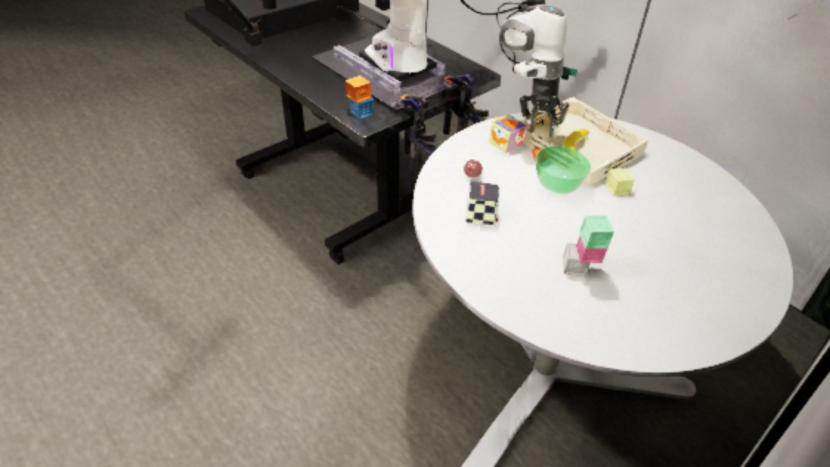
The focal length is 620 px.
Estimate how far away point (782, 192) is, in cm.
231.6
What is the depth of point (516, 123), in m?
1.818
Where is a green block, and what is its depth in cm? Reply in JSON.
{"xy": [598, 238], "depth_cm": 136.7}
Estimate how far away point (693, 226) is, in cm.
165.8
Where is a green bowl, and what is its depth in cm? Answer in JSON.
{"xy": [573, 172], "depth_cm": 174.7}
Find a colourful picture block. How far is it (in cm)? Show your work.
Location: (499, 136)
Edges: (491, 124), (523, 143)
Apparent size = √((523 - 491)² + (143 - 124)²) = 37 px
Real size ≈ 11.3 cm
Depth = focal length · real size / apparent size = 620 · 11.3 / 37 = 189.4 cm
